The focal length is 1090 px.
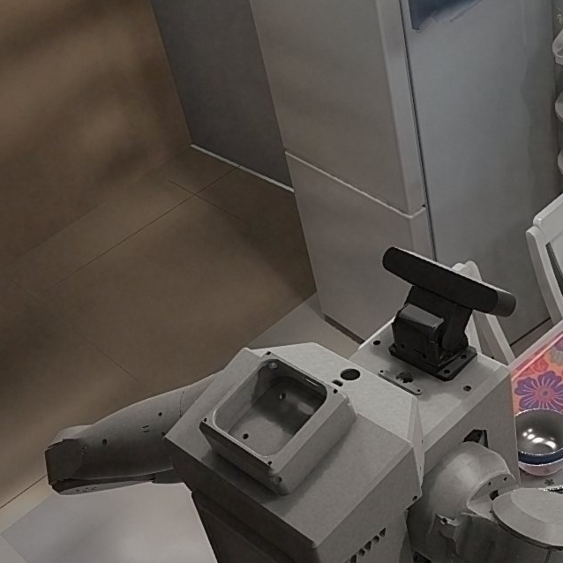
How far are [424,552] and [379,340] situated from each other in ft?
0.92

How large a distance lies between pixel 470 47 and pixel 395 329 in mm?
1587

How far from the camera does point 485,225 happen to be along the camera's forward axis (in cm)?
309.7

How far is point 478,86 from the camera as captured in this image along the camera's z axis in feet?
9.33

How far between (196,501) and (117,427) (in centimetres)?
38.1

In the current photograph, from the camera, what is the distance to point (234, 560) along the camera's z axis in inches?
51.78

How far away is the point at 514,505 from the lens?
1241 mm

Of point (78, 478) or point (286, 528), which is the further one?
point (78, 478)

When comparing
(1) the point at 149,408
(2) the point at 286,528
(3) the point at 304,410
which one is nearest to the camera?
(2) the point at 286,528

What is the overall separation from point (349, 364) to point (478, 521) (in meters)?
0.23

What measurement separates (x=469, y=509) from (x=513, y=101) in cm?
187.8

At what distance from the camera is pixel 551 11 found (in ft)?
9.47

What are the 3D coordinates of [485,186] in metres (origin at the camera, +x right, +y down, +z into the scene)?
(0.556, -0.257, 3.026)

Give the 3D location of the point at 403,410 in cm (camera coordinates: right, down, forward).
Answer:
(13.6, 14.4, 120.8)

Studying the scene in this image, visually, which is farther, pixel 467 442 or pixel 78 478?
pixel 78 478

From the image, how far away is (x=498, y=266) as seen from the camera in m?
3.21

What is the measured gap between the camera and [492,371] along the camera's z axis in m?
1.33

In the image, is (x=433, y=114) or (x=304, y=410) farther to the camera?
(x=433, y=114)

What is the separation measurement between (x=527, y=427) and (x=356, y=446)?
3.238 ft

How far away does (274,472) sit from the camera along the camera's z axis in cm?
113.2

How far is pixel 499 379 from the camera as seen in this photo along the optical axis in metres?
1.33

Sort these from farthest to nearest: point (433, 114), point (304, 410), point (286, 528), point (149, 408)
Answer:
point (433, 114) → point (149, 408) → point (304, 410) → point (286, 528)

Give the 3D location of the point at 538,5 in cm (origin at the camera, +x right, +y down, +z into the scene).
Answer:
(65.0, -69.6, 284.9)
